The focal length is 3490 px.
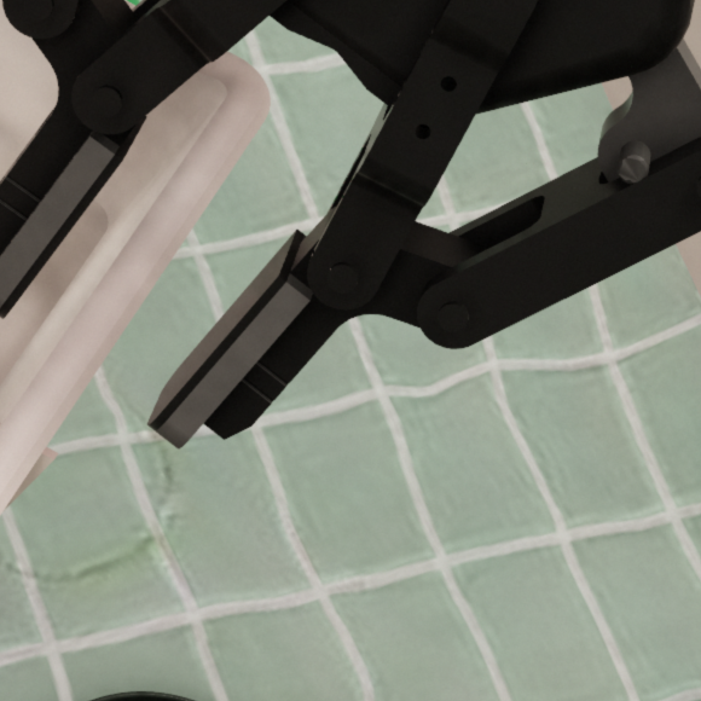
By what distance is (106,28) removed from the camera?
56.0 centimetres

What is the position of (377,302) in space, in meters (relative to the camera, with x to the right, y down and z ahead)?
(0.004, -0.008, 0.573)

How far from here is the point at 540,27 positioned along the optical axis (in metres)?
0.547

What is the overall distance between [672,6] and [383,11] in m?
0.045

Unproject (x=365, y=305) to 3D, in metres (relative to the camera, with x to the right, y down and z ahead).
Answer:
(0.002, -0.007, 0.573)

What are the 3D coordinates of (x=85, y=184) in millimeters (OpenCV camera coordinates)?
(-43, -27, 567)

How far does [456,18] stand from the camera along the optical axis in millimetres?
539

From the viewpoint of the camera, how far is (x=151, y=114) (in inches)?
24.60

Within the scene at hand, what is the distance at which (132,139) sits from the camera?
573mm

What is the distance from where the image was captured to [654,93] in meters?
0.556

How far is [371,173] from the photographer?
55.4cm

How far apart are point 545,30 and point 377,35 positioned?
0.027 m

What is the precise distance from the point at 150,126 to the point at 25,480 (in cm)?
8.6

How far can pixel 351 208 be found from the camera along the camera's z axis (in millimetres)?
561

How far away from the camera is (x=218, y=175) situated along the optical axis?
0.597m

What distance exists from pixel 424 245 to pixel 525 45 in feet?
0.139

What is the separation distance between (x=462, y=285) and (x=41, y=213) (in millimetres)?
70
